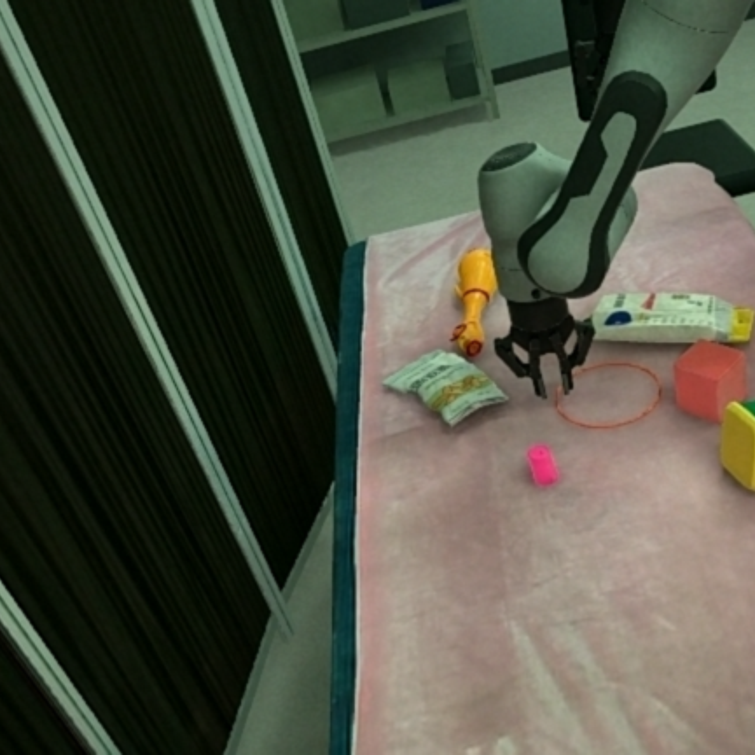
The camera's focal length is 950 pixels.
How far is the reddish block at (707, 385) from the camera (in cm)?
120.3
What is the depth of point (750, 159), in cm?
233.5
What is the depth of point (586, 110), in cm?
256.7
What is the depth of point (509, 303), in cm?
117.8
